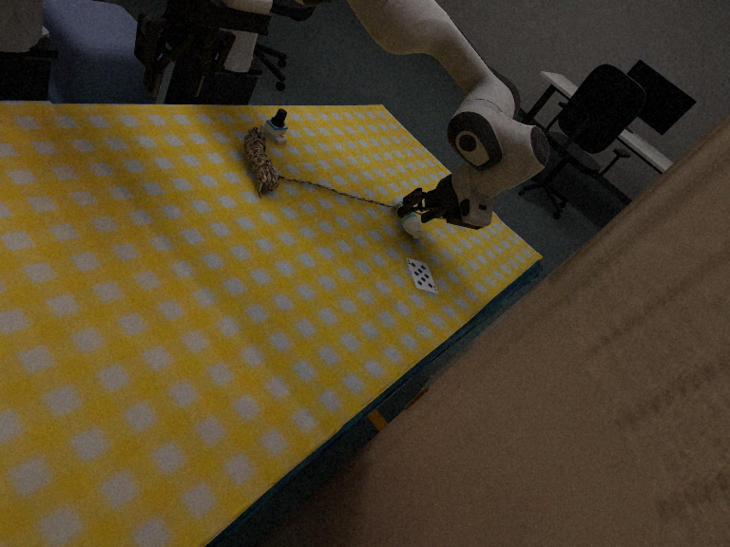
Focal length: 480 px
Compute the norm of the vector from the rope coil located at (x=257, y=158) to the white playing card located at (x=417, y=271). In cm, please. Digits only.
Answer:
39.1
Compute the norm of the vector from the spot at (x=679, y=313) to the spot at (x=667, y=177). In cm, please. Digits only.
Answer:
12.1
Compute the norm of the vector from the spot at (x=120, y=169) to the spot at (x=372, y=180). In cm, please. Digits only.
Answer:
58.2
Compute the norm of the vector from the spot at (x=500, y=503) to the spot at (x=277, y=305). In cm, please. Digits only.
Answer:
42.8
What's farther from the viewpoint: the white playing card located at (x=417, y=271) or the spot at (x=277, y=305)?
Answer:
white playing card located at (x=417, y=271)
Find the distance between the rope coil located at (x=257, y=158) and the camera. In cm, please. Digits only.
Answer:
92.6
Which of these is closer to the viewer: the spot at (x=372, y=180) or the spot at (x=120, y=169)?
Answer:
spot at (x=120, y=169)
